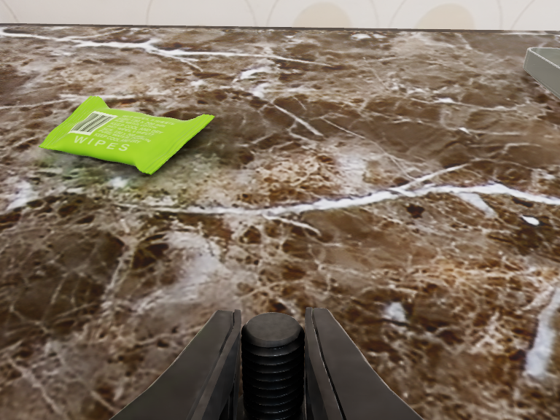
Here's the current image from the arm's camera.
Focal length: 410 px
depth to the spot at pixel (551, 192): 7.7 inches
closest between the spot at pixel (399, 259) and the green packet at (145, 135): The spot at pixel (399, 259)
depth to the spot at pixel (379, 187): 7.8 inches
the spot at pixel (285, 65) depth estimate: 11.5 inches
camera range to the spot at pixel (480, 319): 5.7 inches
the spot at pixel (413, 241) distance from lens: 6.8 inches
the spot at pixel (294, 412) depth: 3.5 inches
